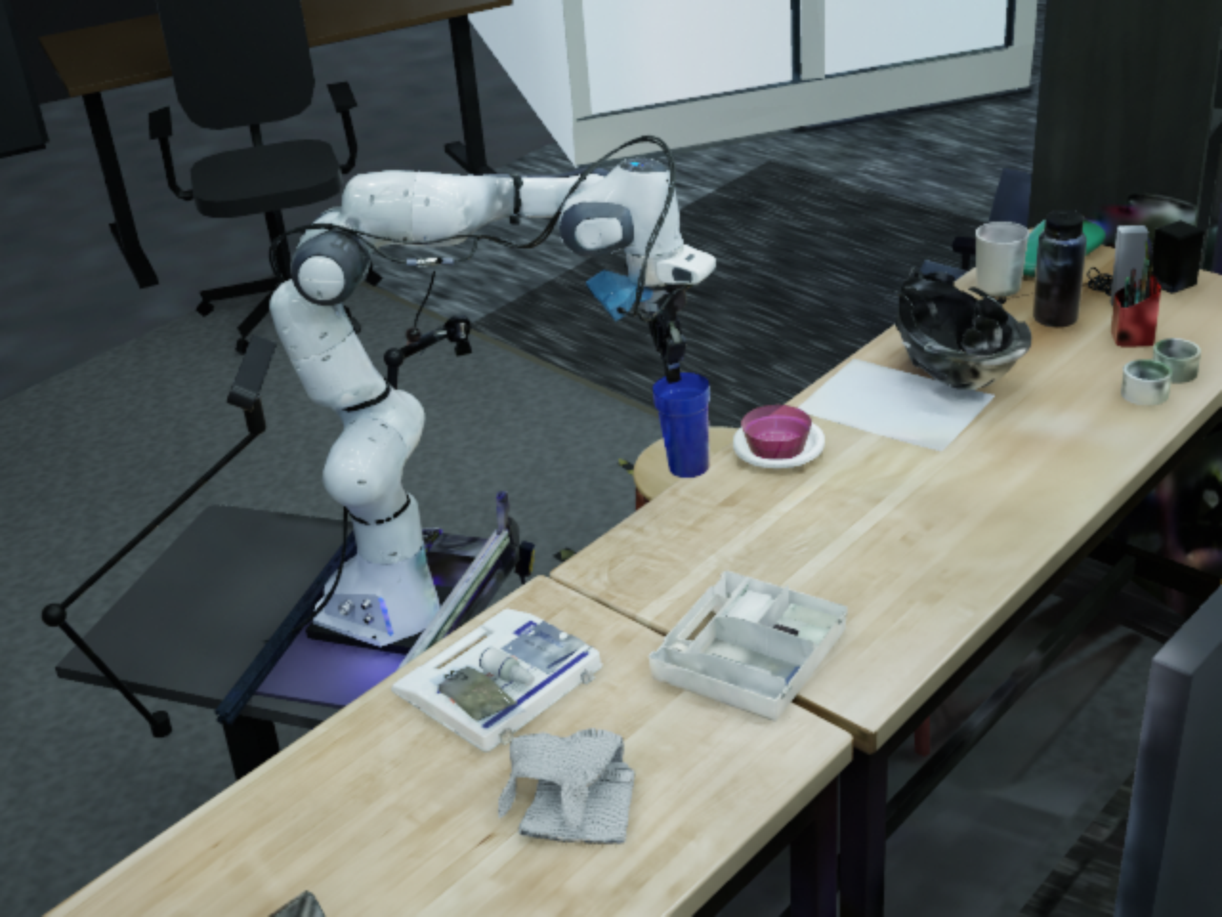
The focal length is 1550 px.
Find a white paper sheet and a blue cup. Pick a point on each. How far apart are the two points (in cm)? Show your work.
White paper sheet: at (841, 398), depth ~ 277.4 cm
Blue cup: at (690, 404), depth ~ 236.0 cm
Gap across the image ~ 29.3 cm
Depth gap = 277.4 - 236.0 = 41.4 cm
Total distance = sqrt(gap across the image**2 + depth gap**2) = sqrt(29.3**2 + 41.4**2) = 50.7 cm
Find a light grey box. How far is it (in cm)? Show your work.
Position in the image: (797, 663)
Opposite edges: (681, 618), (817, 666)
Apparent size = sqrt((817 - 681)**2 + (666 - 618)**2) = 144 px
Real size ~ 20.9 cm
Depth = focal length * real size / apparent size = 1550 * 20.9 / 144 = 225.0 cm
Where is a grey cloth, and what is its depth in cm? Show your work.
Position in the image: (568, 772)
Opposite edges: (510, 775), (631, 793)
Apparent size = sqrt((631 - 510)**2 + (793 - 775)**2) = 122 px
Real size ~ 15.6 cm
Depth = focal length * real size / apparent size = 1550 * 15.6 / 122 = 198.2 cm
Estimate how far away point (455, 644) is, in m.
2.259
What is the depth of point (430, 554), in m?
2.852
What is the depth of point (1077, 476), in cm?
251.6
